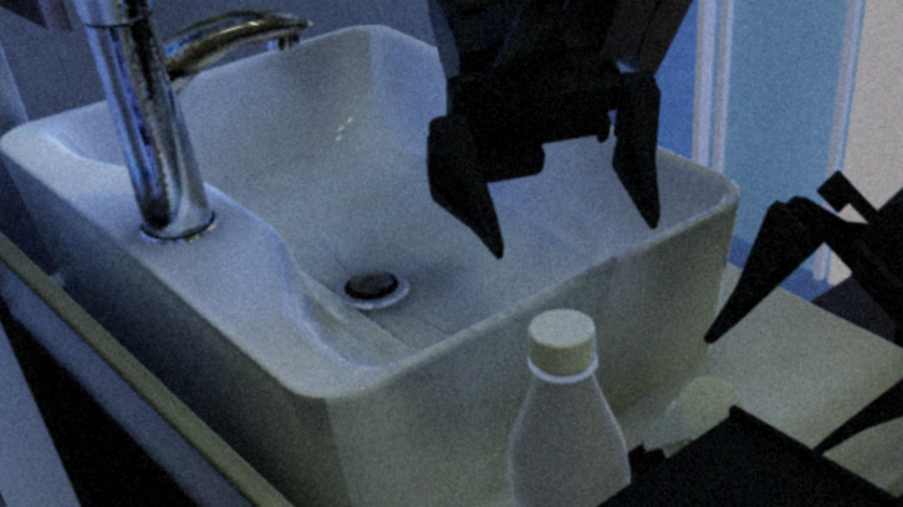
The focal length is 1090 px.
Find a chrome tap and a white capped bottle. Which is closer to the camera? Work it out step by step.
Chrome tap: pixel (168, 205), depth ≈ 70.7 cm
White capped bottle: pixel (572, 345), depth ≈ 47.7 cm
Comparison: 47.7 < 70.7
Answer: white capped bottle
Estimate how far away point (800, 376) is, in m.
0.831
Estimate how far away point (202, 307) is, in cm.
66.3
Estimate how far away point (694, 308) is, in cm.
80.0
